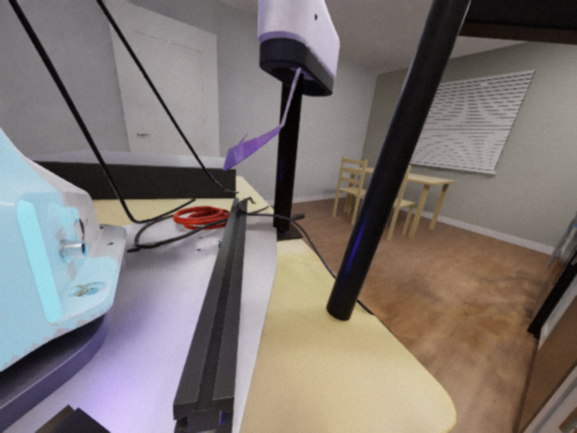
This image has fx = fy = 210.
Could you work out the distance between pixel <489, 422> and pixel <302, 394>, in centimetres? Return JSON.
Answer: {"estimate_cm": 133.3}
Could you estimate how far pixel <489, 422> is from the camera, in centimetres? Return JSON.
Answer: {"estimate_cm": 87.4}
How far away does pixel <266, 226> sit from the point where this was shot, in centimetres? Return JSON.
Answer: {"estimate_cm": 40.6}
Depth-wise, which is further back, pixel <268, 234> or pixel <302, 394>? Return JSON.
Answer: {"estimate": "pixel <268, 234>"}
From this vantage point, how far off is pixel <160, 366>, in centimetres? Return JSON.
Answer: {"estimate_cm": 14.9}
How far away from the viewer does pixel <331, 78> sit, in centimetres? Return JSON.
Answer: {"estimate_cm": 32.4}
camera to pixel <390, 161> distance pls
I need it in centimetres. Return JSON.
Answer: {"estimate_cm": 18.4}
